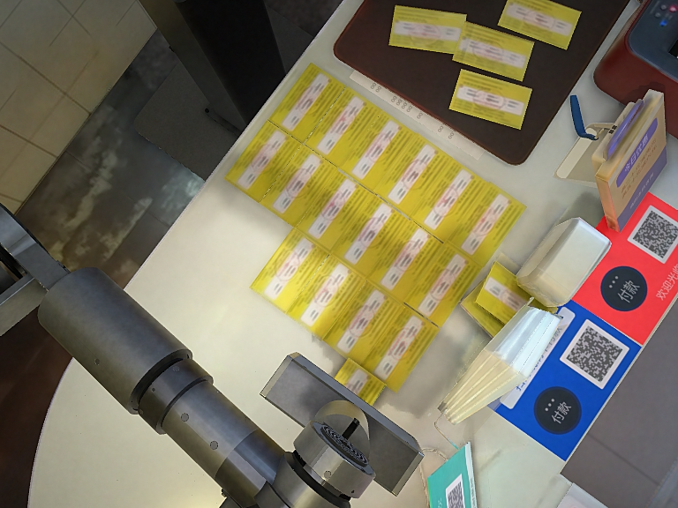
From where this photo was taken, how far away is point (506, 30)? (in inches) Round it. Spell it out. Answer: Thirty inches.
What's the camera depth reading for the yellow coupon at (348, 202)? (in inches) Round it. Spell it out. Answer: Thirty inches.
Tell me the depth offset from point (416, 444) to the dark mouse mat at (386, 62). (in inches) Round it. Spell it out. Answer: Seven inches.
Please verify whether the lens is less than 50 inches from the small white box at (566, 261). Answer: Yes.
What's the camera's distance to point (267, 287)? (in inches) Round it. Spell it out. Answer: Twenty-nine inches.
